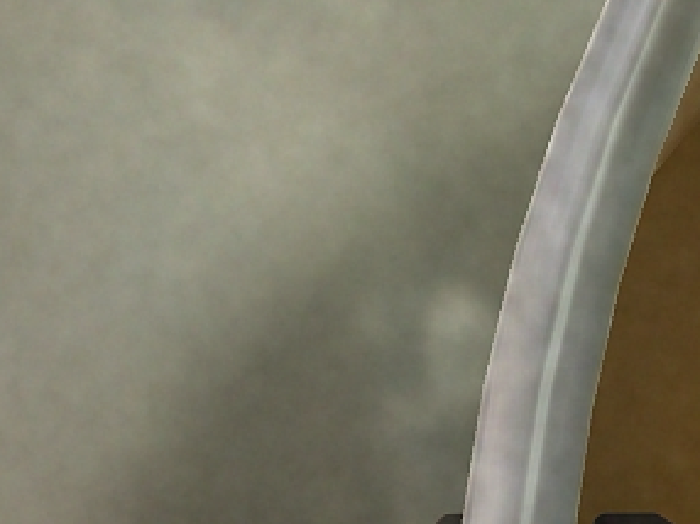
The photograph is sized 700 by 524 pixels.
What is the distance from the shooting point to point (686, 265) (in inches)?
5.97

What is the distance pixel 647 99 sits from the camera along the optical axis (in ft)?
0.289

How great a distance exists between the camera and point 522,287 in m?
0.086

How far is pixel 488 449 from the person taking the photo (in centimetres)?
8.4

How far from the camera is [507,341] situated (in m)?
0.085

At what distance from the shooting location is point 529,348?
8.4cm

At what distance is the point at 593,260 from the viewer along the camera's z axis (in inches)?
3.37

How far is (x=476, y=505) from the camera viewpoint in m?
0.084
